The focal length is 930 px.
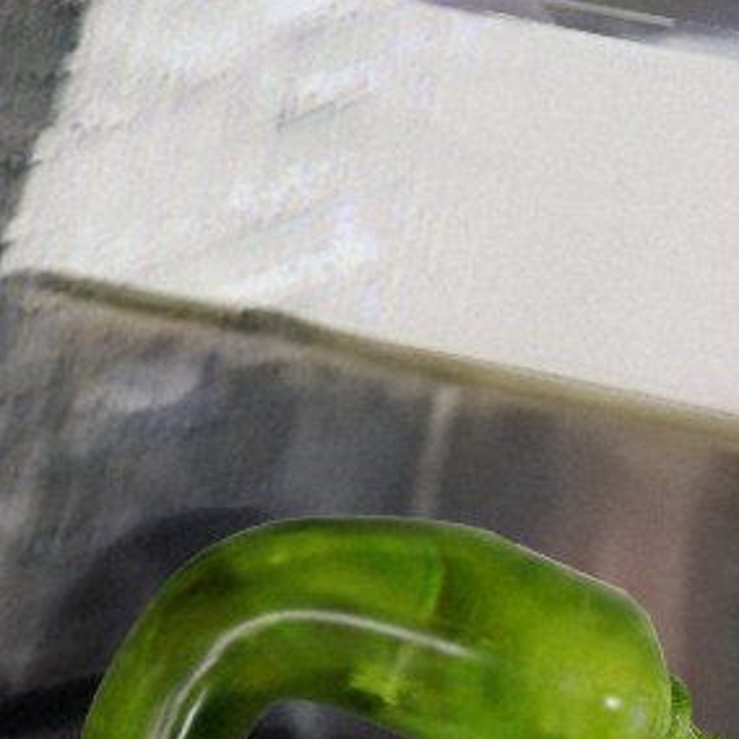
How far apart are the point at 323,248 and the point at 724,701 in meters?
0.155

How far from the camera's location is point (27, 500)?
0.761 feet

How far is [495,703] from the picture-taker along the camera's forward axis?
156 millimetres

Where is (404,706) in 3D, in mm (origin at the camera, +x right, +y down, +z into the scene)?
(6, 58, 159)

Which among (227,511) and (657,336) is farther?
(657,336)

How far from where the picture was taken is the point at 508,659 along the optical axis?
0.514 feet

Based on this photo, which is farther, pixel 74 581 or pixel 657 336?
pixel 657 336

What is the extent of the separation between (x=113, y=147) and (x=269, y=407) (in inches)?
3.60

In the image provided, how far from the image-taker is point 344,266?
270 mm

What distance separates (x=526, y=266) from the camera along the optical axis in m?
0.276

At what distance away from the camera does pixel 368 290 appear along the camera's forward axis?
26.8 centimetres

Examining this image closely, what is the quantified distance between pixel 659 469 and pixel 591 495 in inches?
0.75

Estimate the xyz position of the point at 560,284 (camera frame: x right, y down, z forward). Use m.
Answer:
(0.051, -0.022, 0.276)

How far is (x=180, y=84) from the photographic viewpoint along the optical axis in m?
0.281

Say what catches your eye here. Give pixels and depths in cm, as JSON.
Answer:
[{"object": "curved green pepper", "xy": [193, 680], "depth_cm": 15.6}]

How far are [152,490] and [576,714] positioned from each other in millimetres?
126

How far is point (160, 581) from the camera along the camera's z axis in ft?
0.752
